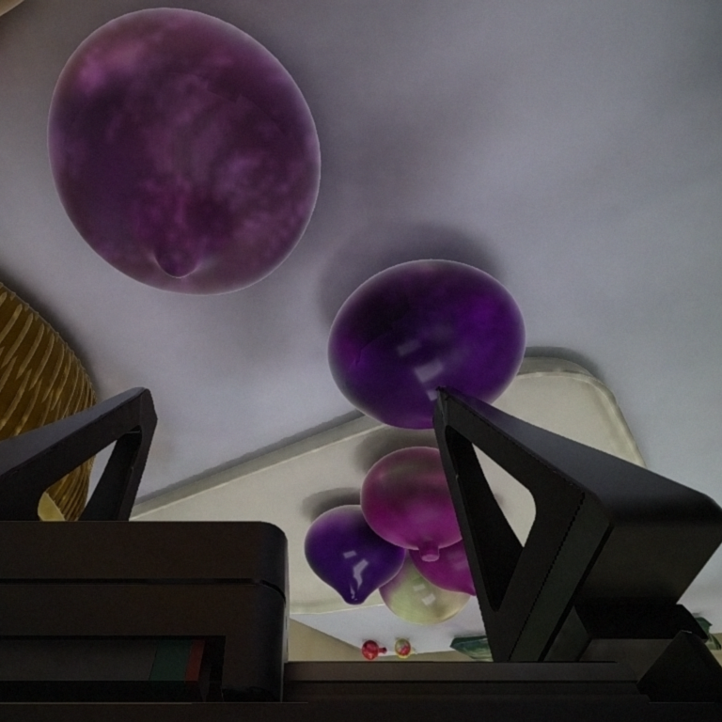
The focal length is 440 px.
You're looking through the wrist camera. How would you move to aim straight at the purple onion near 415,308, in cm? Answer in a sentence. Answer: Correction is 4 centimetres to the right and 2 centimetres up.
how much do we shift the wrist sideways to center the fingers on the surface at 485,289
Give it in cm. Tell me briefly. Answer: About 7 centimetres to the right, I think.
To get my fingers lined up with the surface at 16,385, which way and how far do I move sideways, in cm? Tell me briefly. Answer: Roughly 12 centimetres to the left for the surface at 16,385.
Is the separation between the surface at 304,506 and the tool tip below 47 centimetres? Answer: yep
Measured only along the gripper's pointing direction, how far away from the fingertips is the purple onion near 415,308, in cm? Tell me briefly. Answer: 3 centimetres forward.
